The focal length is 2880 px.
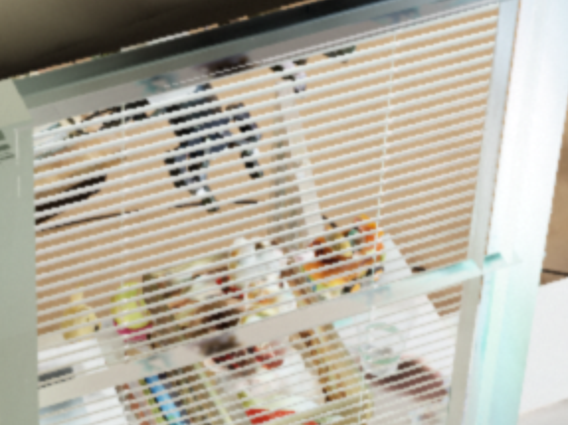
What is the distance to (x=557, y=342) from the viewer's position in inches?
166.21

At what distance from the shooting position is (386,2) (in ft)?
9.834

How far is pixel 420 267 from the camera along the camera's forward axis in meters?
5.487

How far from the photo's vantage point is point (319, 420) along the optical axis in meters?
3.606
